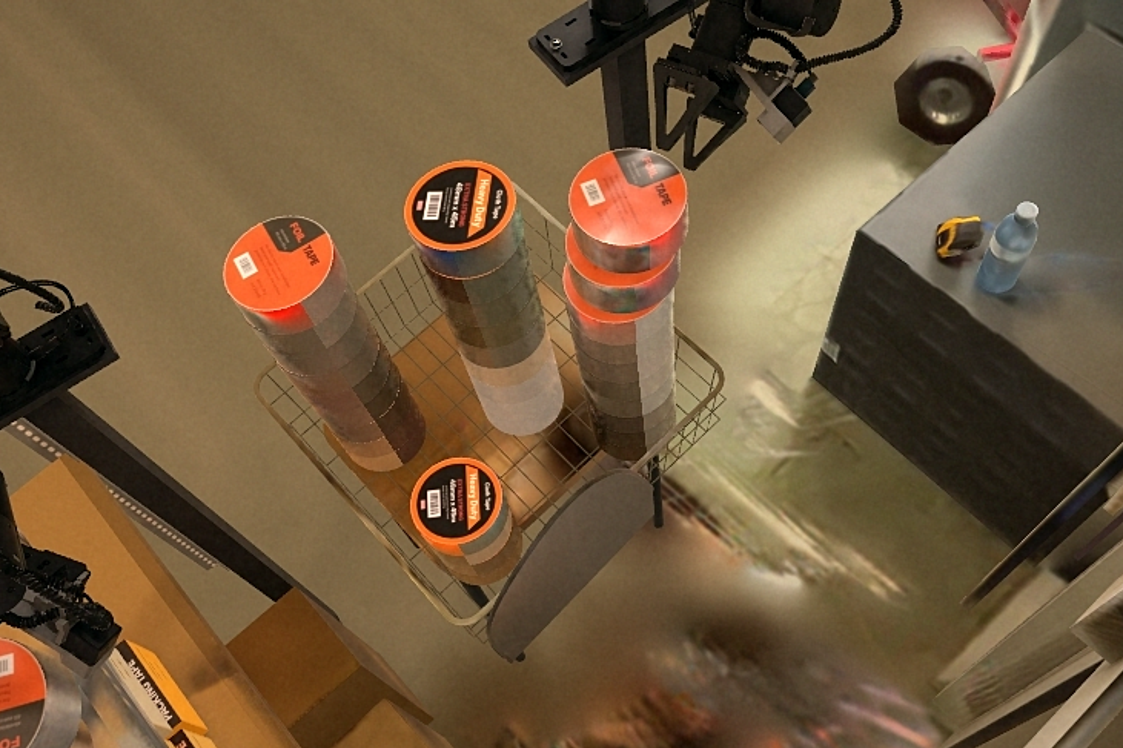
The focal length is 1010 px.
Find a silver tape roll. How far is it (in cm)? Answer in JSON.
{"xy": [642, 197], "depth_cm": 107.5}
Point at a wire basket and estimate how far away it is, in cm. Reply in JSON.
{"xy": [361, 515], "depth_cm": 137.0}
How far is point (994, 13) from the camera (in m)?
2.113
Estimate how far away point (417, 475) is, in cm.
153.3
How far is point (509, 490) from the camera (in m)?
1.508
